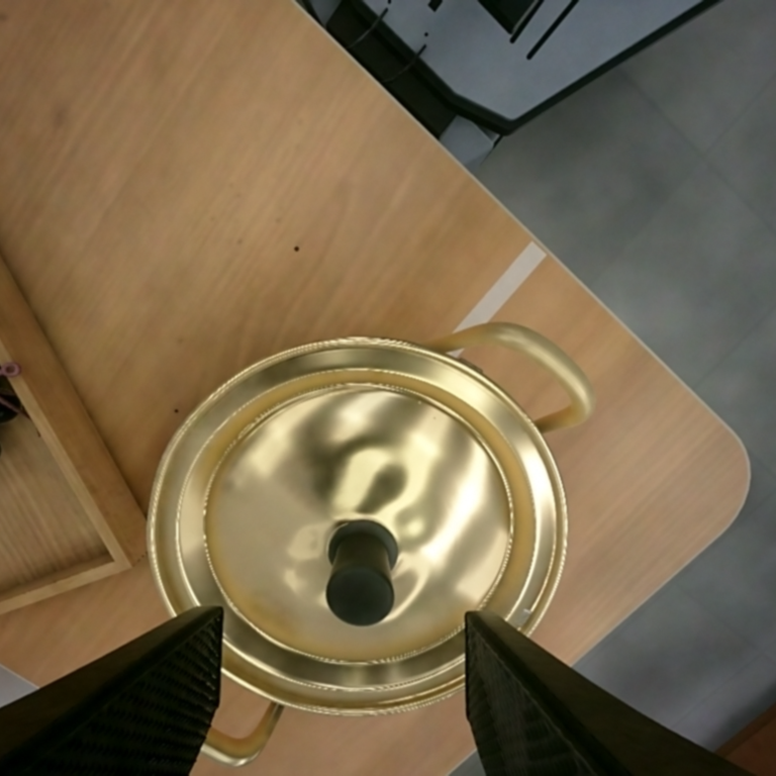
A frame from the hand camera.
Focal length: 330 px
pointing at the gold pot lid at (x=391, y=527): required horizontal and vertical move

Right by 16 mm / up by 12 mm.

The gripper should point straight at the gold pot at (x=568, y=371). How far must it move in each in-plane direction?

Right by 68 mm / up by 68 mm.

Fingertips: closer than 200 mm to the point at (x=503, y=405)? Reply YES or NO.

YES.

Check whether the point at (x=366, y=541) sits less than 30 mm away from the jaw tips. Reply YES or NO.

NO.

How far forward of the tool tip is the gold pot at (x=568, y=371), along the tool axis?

21 mm.

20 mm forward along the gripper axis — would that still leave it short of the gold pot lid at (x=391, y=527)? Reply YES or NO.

YES.

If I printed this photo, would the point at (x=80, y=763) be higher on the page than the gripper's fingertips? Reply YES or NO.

NO.

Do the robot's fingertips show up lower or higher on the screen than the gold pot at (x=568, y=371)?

Lower.

